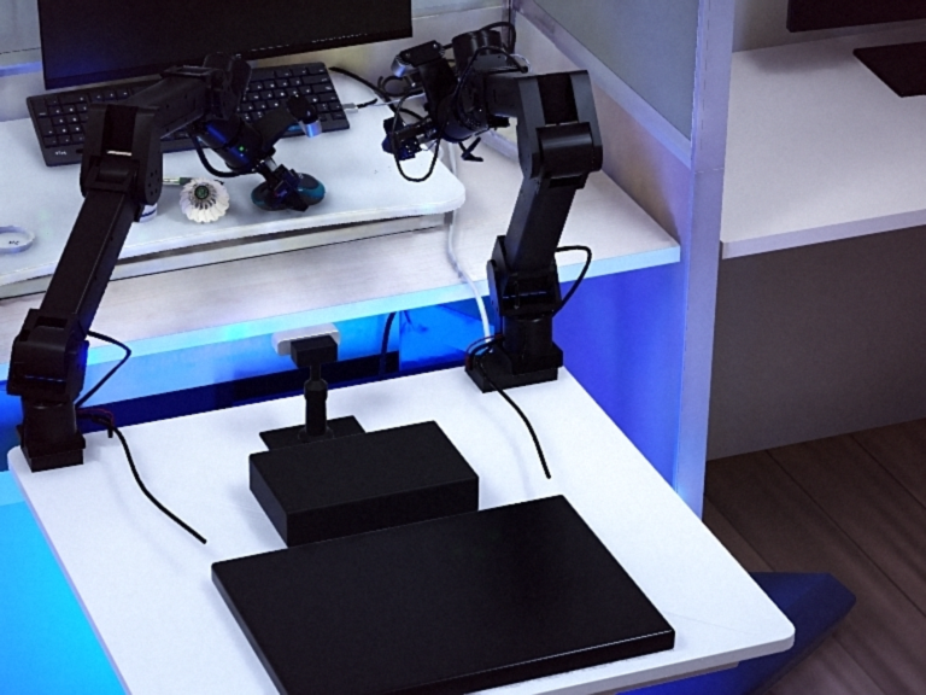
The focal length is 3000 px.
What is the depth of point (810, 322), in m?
4.933
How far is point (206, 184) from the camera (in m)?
3.968
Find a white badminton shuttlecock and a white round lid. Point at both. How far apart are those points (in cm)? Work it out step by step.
White badminton shuttlecock: pixel (206, 192), depth ≈ 398.9 cm
White round lid: pixel (9, 235), depth ≈ 389.7 cm
Difference in the image plane ≈ 25.7 cm
Depth difference = 398.9 − 389.7 = 9.2 cm
Distance = √(difference in the image plane² + depth difference²) = √(25.7² + 9.2²) = 27.3 cm
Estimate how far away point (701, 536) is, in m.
3.376
